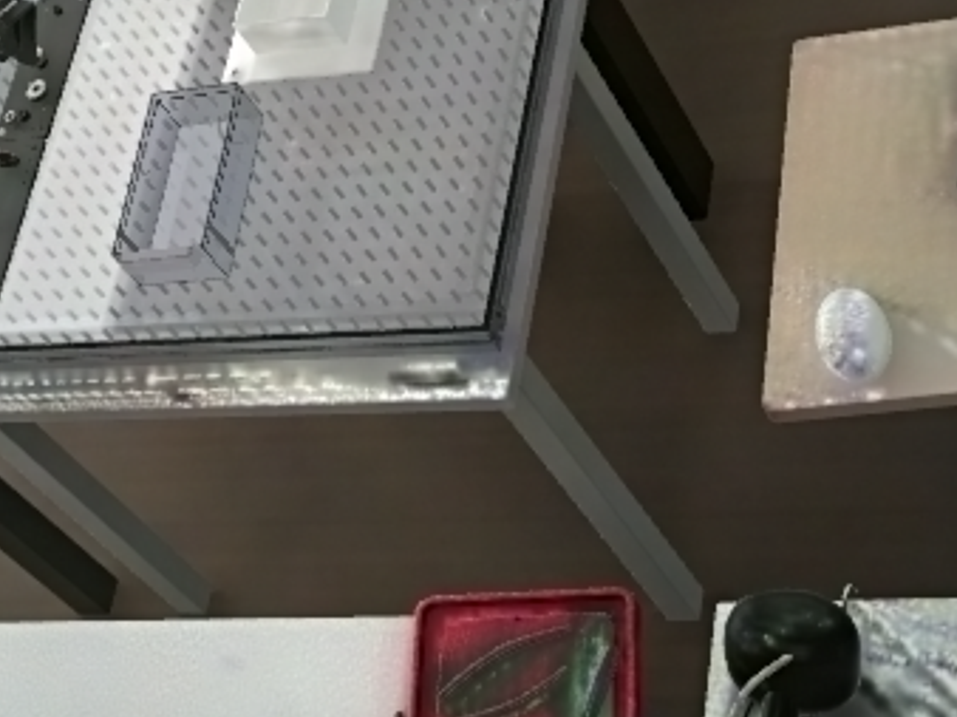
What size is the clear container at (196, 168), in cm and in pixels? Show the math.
Real size ≈ 20.9 cm
Edge pixels: (166, 282), (210, 85)
Apparent size = √((210 - 166)² + (282 - 85)²) = 202 px
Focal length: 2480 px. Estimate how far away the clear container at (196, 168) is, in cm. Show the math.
Distance = focal length × real size / apparent size = 2480 × 20.9 / 202 = 256.6 cm
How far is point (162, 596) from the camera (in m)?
3.129
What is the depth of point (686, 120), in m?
3.143
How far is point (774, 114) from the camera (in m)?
3.232
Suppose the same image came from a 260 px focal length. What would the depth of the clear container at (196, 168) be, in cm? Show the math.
Distance = focal length × real size / apparent size = 260 × 20.9 / 202 = 26.9 cm
